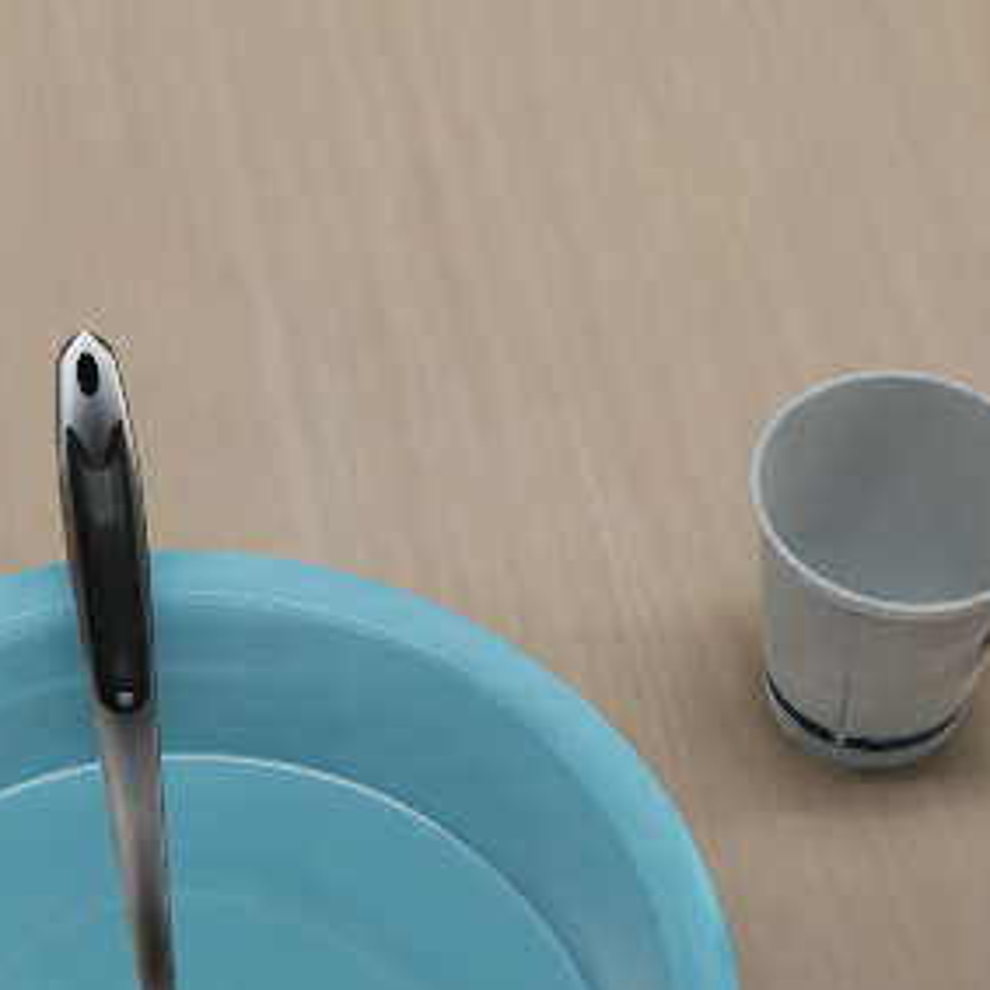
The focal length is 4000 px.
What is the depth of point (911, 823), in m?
1.069
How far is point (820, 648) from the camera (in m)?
1.037
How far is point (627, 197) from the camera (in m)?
1.210
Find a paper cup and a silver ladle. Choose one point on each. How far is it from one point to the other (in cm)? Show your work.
Paper cup: at (897, 470), depth: about 107.4 cm
Silver ladle: at (120, 515), depth: about 98.3 cm
Offset across the image: about 20.7 cm
Depth offset = 107.4 - 98.3 = 9.1 cm
Total distance = sqrt(offset across the image^2 + depth offset^2) = sqrt(20.7^2 + 9.1^2) = 22.6 cm
